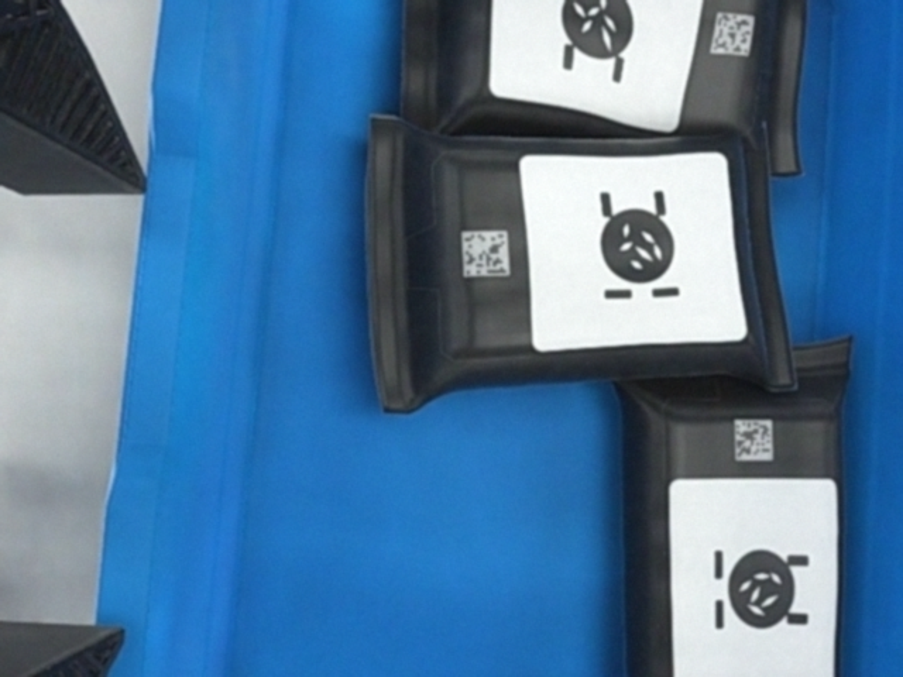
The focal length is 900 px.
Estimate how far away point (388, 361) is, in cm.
25.4
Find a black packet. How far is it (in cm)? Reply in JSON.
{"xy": [597, 254], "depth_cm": 25.2}
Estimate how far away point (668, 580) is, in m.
0.264
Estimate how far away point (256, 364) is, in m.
0.269
